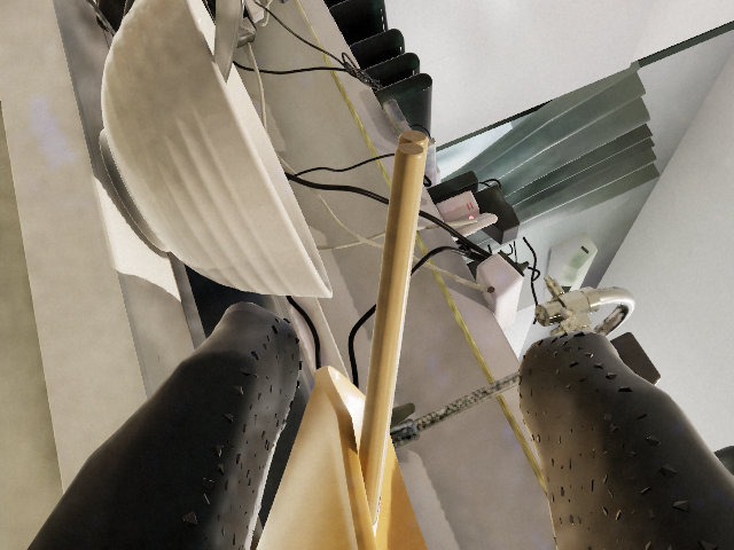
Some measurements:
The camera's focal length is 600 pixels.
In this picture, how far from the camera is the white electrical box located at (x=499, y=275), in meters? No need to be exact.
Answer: That's 0.78 m.
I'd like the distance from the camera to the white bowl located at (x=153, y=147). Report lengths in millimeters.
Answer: Depth: 224 mm.
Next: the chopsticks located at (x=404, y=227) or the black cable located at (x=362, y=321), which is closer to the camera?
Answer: The nearer one is the chopsticks.
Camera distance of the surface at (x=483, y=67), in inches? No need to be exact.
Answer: Maybe 67 in.
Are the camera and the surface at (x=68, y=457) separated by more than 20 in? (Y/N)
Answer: N.
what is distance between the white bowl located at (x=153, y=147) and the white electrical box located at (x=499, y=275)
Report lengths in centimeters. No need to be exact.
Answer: 61 cm
